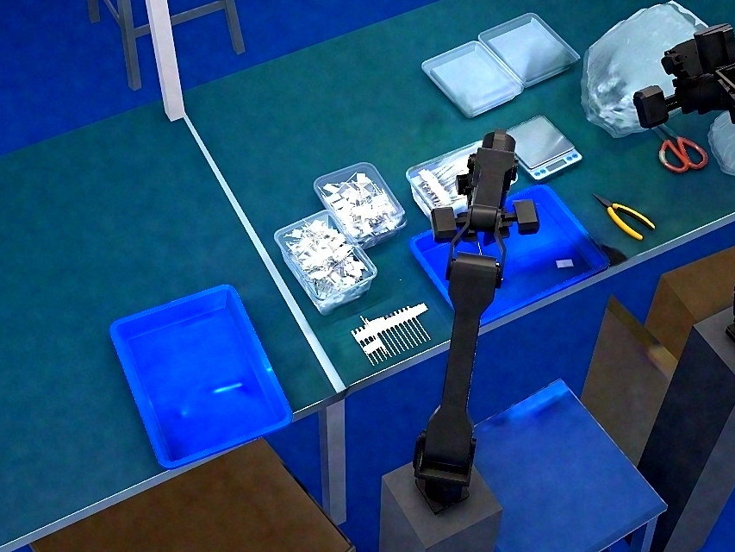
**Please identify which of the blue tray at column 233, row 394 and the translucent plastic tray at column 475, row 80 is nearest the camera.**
The blue tray is closer.

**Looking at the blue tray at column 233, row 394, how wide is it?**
22 cm, roughly.

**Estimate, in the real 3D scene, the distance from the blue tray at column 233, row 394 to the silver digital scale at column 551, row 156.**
Around 78 cm, point to point.

